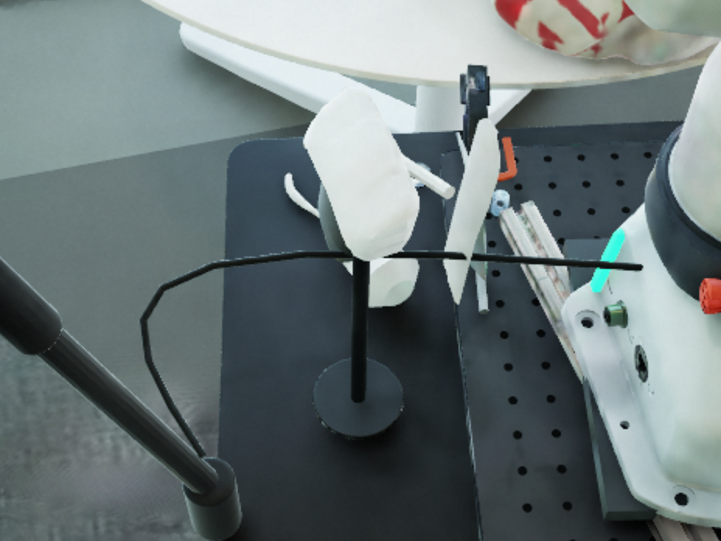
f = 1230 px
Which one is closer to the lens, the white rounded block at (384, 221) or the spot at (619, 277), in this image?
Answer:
The white rounded block at (384, 221).
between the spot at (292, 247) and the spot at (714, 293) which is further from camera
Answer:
The spot at (292, 247).
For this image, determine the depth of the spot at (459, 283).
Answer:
776 mm.
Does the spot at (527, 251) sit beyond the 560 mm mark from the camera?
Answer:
Yes.
